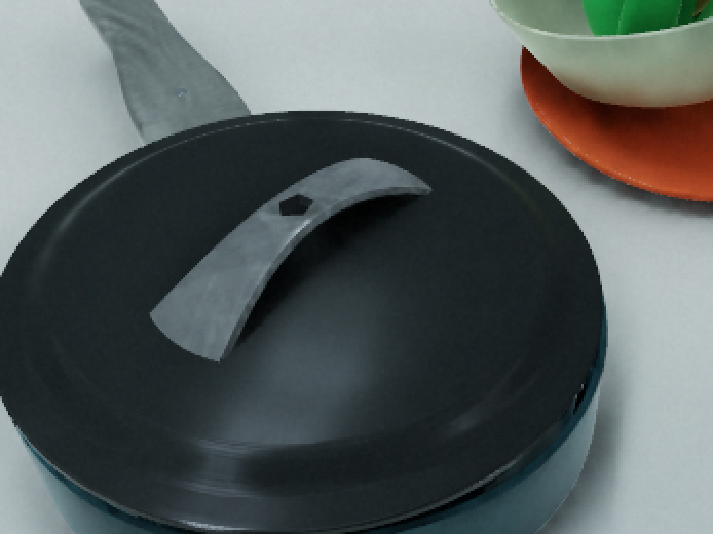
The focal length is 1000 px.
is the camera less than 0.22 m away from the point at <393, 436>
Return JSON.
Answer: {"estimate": true}
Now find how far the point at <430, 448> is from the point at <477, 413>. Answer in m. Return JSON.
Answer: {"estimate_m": 0.01}
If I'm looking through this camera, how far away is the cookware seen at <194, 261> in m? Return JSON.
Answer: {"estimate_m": 0.18}
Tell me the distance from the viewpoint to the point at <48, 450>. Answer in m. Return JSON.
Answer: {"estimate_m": 0.16}
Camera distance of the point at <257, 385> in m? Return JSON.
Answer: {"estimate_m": 0.16}
